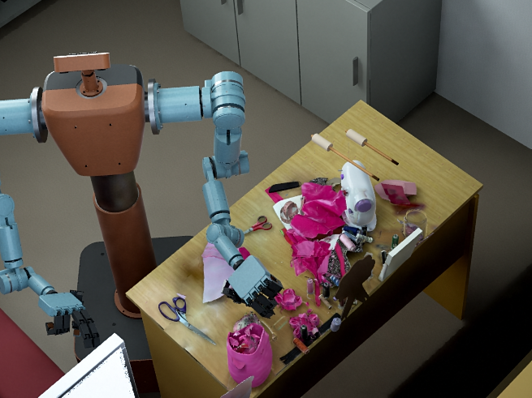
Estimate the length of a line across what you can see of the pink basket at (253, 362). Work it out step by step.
Physical span: about 13.2 cm
Edge pixels: (227, 356), (272, 353)
Span in the image = sqrt((272 - 227)^2 + (356 - 353)^2) = 45 px
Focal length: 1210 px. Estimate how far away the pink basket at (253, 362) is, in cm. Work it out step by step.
Depth = focal length * physical span / span in the image = 1210 * 13.2 / 45 = 354.9 cm
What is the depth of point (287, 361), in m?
3.544
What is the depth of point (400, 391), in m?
4.282
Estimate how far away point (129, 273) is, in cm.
407.3
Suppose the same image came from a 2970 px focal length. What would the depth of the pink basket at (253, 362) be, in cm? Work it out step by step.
Depth = focal length * physical span / span in the image = 2970 * 13.2 / 45 = 871.2 cm
